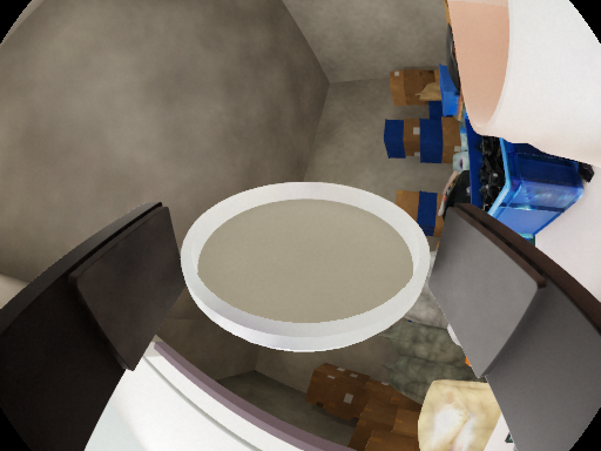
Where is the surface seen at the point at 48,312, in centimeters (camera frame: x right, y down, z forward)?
(-4.1, 1.4, 2.2)

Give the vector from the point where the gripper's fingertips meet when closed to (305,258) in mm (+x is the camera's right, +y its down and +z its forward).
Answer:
(0, 5, 16)

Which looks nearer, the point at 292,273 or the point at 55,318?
the point at 55,318

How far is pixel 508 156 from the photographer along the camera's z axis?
21.1 cm

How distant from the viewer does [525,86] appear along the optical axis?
0.023 meters

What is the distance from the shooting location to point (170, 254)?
0.062 meters

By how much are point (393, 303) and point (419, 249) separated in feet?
0.088

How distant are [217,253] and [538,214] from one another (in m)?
0.414

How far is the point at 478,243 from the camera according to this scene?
0.043 m

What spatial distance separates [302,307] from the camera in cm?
6.2

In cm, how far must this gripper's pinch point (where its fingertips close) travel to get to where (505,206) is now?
32.8

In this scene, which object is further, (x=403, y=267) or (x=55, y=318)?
(x=403, y=267)

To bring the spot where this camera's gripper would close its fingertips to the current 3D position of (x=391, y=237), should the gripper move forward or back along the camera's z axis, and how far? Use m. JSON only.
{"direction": "forward", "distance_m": 0.027}

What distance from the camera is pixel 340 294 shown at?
6.6 centimetres

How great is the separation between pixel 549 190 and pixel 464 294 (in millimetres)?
302

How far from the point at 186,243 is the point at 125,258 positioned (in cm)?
3.2

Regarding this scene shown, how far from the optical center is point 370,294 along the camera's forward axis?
0.216 ft

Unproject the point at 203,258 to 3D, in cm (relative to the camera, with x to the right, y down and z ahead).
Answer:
(-3.4, 1.2, 8.0)

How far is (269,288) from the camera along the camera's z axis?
0.068 m

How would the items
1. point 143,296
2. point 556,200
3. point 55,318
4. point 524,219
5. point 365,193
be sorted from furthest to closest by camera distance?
point 524,219, point 556,200, point 365,193, point 143,296, point 55,318

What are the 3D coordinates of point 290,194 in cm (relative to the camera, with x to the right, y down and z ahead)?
(-0.5, -1.6, 12.2)

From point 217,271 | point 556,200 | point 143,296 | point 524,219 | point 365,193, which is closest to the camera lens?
point 143,296

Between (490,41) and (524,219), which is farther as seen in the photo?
(524,219)

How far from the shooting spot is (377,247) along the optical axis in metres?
0.086

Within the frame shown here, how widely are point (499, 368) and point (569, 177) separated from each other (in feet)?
1.094

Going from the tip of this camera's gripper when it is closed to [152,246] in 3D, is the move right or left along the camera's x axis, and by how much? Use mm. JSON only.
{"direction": "left", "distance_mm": 39}
